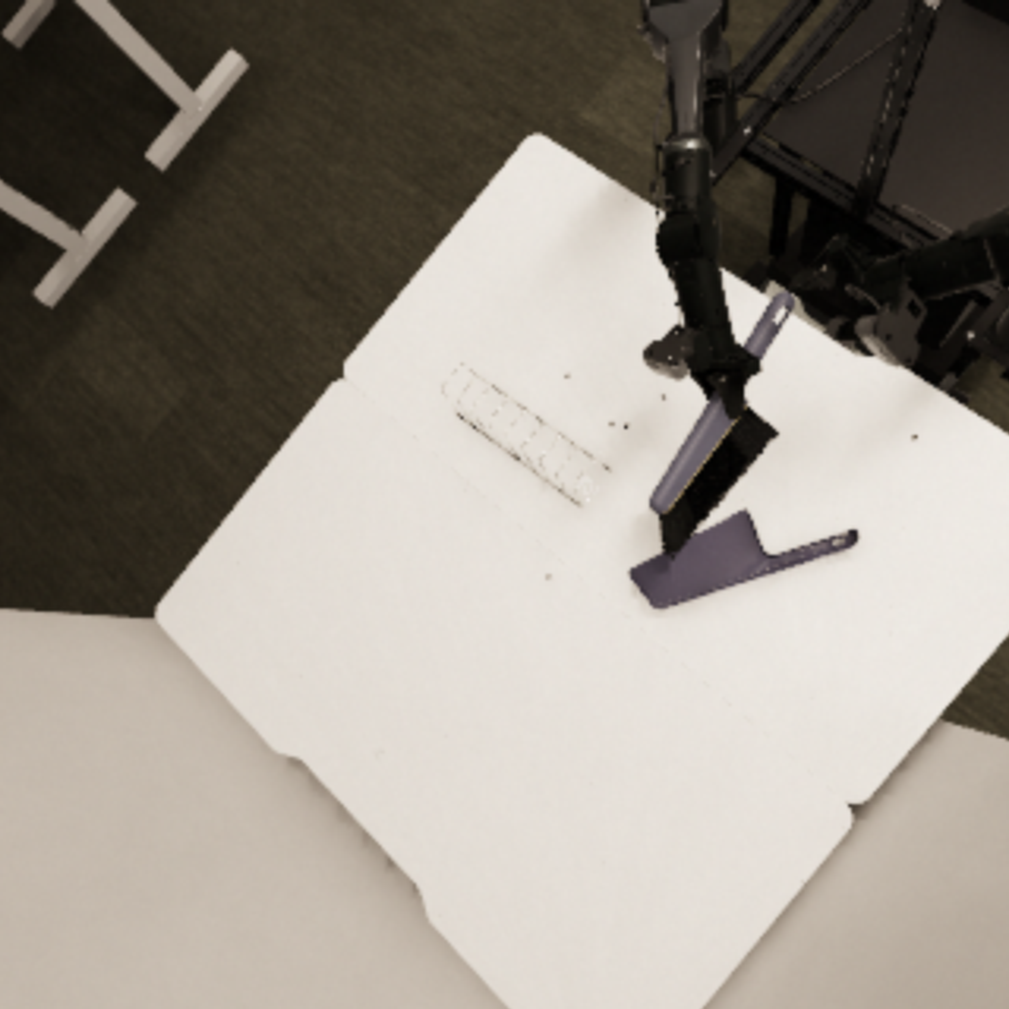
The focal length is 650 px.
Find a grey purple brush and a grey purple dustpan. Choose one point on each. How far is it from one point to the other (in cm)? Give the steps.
Grey purple brush: at (711, 458), depth ≈ 92.0 cm
Grey purple dustpan: at (736, 559), depth ≈ 106.3 cm
Gap across the image ≈ 15.6 cm
Depth gap = 106.3 - 92.0 = 14.3 cm
Distance = sqrt(gap across the image^2 + depth gap^2) = sqrt(15.6^2 + 14.3^2) = 21.2 cm
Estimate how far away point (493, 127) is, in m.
2.143
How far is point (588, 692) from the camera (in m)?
1.086
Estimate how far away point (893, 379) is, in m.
1.056
